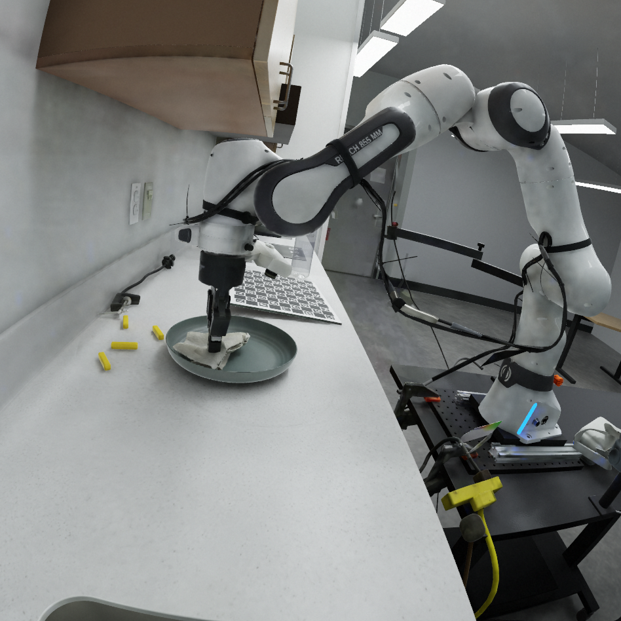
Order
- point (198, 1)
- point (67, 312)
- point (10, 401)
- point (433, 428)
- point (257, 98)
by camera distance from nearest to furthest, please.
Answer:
point (198, 1) → point (10, 401) → point (67, 312) → point (257, 98) → point (433, 428)

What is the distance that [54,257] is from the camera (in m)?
0.56

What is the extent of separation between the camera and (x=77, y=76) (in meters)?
0.45

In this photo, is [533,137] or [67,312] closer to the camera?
[533,137]

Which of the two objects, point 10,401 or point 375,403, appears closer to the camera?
point 10,401

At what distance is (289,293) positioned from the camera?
3.637 feet

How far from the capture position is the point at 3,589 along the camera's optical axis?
0.18 meters

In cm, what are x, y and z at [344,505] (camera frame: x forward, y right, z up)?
(40.1, 4.4, -22.9)

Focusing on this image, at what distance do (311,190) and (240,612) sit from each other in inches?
18.19

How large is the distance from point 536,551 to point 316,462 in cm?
128.4

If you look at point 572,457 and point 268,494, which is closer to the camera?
point 268,494

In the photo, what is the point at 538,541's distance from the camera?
47.60 inches

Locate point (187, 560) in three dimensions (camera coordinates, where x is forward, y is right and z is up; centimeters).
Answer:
(28.7, -11.6, -23.8)

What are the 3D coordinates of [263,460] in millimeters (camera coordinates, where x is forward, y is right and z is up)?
(450, -59, -192)

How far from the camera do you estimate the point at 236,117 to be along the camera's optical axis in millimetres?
903

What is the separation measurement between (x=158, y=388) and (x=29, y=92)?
0.52 metres

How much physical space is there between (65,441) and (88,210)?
1.607 ft

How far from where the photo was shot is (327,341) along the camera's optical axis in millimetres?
857

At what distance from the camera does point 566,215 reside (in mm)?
546

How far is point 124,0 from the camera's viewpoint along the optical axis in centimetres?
35.4

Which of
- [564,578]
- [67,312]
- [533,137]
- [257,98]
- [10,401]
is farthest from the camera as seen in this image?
[564,578]

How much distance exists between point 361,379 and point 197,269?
779mm

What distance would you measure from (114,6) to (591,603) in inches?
85.96
